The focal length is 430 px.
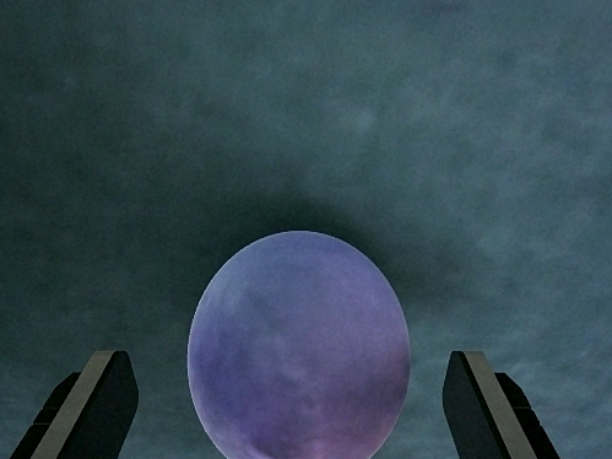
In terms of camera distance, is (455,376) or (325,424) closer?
(325,424)

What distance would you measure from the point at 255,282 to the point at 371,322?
27mm

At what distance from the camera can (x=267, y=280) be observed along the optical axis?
9.3cm

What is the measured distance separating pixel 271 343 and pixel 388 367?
27 mm

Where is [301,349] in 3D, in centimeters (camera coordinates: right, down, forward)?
(-0.1, 2.5, 8.6)

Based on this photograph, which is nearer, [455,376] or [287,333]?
[287,333]

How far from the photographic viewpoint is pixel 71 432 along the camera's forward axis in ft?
0.284

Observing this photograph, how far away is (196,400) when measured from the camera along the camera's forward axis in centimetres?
10.0

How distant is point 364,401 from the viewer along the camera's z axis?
0.090 meters

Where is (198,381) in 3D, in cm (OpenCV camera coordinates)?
(-2.5, 3.5, 9.8)

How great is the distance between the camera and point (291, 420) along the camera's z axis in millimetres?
87

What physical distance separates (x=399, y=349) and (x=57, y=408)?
0.263 feet

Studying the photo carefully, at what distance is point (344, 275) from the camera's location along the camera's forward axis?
0.095m

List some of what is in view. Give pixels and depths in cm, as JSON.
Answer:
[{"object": "purple egg", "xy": [277, 360], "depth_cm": 8.6}]

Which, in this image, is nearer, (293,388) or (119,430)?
(293,388)

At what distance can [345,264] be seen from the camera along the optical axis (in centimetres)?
9.8

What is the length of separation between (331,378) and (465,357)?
1.54 inches

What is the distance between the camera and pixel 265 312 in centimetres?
8.9
